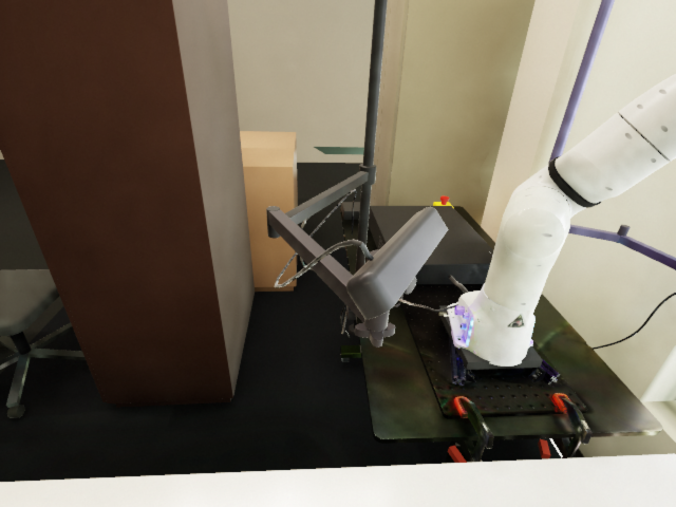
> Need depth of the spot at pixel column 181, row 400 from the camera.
1.75 meters
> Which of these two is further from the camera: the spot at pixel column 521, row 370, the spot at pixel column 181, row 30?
The spot at pixel column 181, row 30
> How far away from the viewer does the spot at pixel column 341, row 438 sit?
1.63 meters
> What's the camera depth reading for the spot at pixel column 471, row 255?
1.19 meters
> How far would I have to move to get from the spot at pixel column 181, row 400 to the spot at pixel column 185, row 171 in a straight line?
1.14 meters
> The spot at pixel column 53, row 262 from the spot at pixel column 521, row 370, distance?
1.55 meters
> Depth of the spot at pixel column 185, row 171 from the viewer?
1.21 meters
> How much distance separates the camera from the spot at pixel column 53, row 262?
1.33 meters
